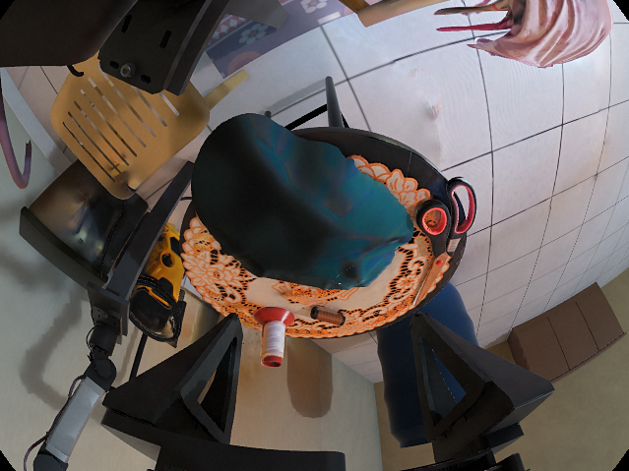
If I'm looking through this camera, how far away is the teal fabric at pixel <308, 202>?
The teal fabric at pixel <308, 202> is at a depth of 10.8 inches.
What's the range from the camera to the point at <392, 353>?
The point at <392, 353> appears at a camera distance of 47.9 inches.
Please tell me the depth of the point at <182, 237> as seen from the camera.
The estimated depth of the point at <182, 237> from the camera is 12.5 inches.
What is the depth value of the point at <176, 442>?
In this image, the depth of the point at <176, 442> is roughly 1.8 inches.
Which one is deeper in the image, the point at <134, 76> or the point at <216, 168>?
Between the point at <216, 168> and the point at <134, 76>, the one lying at greater depth is the point at <216, 168>.
Is the point at <471, 410> more than 5 inches from where the picture was taken? Write 1 for yes and 0 for no.
0
Along the viewing direction, how far away is the point at <408, 207>?
Seen from the camera, the point at <408, 207> lies at a depth of 11.5 inches.
